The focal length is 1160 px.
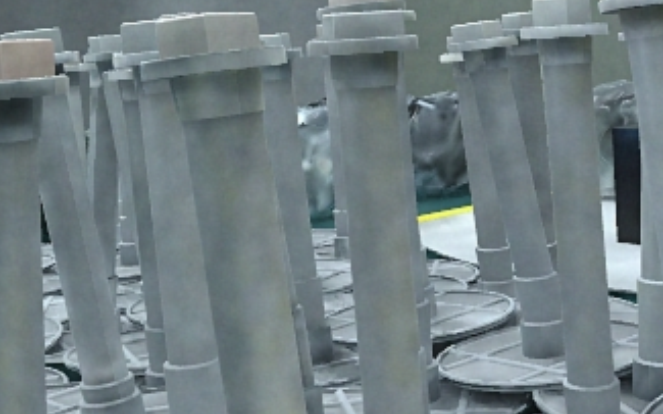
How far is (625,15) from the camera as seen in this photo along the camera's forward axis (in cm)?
31.4

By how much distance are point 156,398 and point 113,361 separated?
1.97 inches

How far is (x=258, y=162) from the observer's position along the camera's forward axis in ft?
0.74

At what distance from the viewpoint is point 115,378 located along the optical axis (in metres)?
0.41

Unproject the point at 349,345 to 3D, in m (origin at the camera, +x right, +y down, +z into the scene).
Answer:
(0.009, 0.062, 0.523)

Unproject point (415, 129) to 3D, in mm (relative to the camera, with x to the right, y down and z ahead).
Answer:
(74, -68, 1014)

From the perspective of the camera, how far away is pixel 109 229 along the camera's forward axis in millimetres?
598

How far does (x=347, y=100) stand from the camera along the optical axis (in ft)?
0.94

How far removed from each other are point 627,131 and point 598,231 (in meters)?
0.36

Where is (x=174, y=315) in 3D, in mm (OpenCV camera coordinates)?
(-46, 32, 350)

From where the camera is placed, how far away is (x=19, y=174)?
0.767 ft

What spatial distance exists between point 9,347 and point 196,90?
64mm

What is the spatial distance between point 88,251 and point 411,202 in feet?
0.40

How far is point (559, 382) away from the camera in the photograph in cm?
43.1

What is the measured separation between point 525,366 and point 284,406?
0.808 ft

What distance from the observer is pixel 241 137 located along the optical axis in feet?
0.73

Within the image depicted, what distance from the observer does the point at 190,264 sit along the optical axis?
34.8cm

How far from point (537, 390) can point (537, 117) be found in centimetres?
13.8
